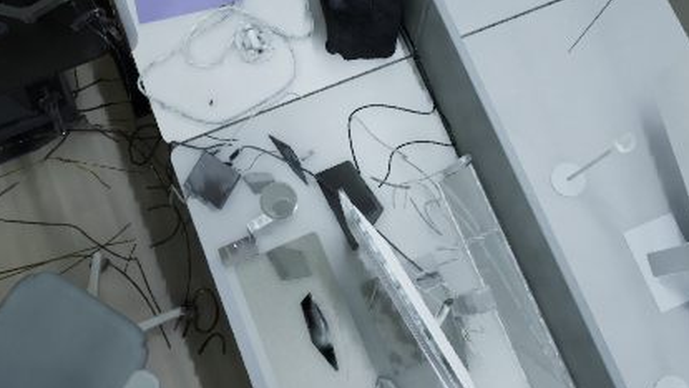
is the spot at pixel <631, 121> more distant from the lens than the computer monitor seen at <442, 352>
(Y/N) Y
How far back from the lens is the spot at pixel <183, 349> (m)? 2.63 m
How much is the distance from the computer monitor seen at <442, 352> to the long translucent box seen at <472, 214> (m)? 0.56 m
Say whether the long translucent box seen at <472, 214> is located less than 0.96 m from the camera that shot this. (Y/N) N
How far away does the spot at pixel <161, 93> sit from the point where this was shot (m)? 2.05 m
